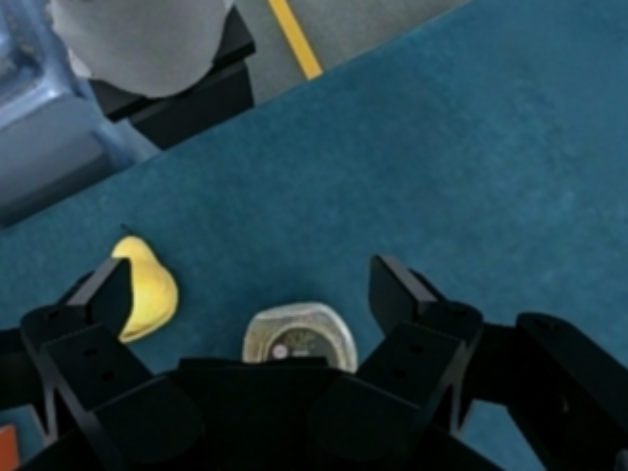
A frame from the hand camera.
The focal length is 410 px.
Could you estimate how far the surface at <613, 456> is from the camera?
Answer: 8.1 cm
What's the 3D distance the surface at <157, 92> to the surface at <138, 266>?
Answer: 17.0 cm
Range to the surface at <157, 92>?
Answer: 36.8 cm
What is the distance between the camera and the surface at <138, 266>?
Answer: 34.5 cm
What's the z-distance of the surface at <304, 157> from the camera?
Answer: 40.7 cm
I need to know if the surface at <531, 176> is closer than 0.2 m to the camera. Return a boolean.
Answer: false
